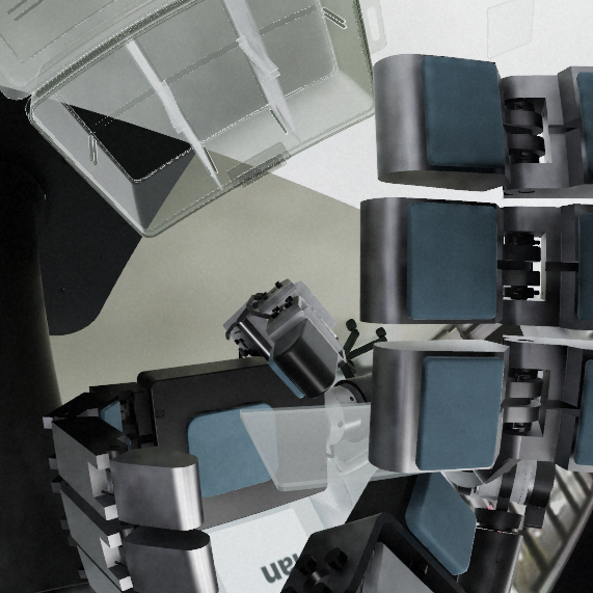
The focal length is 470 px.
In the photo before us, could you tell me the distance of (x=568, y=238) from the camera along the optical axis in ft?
0.282

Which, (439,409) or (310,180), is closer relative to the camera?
(439,409)

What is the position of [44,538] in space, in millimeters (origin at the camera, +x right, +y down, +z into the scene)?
(-211, 191, 310)

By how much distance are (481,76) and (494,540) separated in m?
0.611

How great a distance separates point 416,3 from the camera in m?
0.260

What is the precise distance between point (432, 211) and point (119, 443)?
14.4 centimetres

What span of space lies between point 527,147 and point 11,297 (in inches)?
19.96

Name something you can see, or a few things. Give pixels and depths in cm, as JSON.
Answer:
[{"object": "clear divider", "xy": [511, 32], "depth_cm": 30.3}]

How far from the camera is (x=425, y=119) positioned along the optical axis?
0.267 feet

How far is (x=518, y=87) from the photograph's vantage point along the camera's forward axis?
3.47 inches

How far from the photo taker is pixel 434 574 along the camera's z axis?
8.2 centimetres

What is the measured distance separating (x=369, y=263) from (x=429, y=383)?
26 millimetres

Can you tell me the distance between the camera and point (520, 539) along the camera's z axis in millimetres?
522

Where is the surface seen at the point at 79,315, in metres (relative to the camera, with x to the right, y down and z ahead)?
(-0.434, 0.031, 0.871)

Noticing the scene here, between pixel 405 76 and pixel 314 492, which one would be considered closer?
pixel 405 76

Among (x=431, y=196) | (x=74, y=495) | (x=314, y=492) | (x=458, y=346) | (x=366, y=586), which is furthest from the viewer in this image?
(x=431, y=196)

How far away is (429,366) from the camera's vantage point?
0.267 feet

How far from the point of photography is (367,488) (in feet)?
0.338
